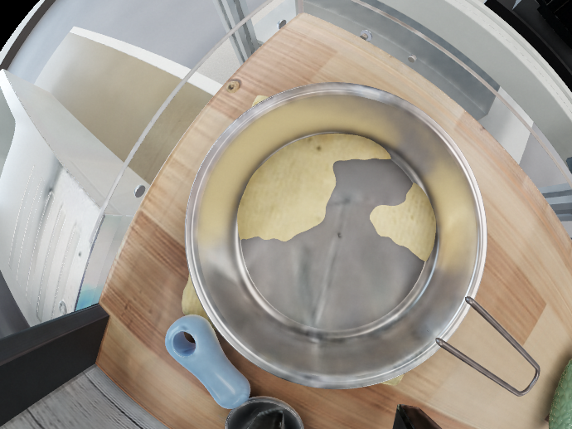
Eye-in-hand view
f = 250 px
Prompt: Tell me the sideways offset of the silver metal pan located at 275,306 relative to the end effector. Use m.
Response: Left by 0.028 m

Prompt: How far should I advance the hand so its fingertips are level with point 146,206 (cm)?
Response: 1.1 cm

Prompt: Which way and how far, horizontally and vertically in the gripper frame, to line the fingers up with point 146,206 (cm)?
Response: Left by 9.2 cm; up by 10.3 cm

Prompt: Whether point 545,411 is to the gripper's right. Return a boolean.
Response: True

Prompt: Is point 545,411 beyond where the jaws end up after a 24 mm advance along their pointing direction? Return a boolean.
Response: False

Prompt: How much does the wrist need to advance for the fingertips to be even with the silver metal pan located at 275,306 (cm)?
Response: 0.5 cm

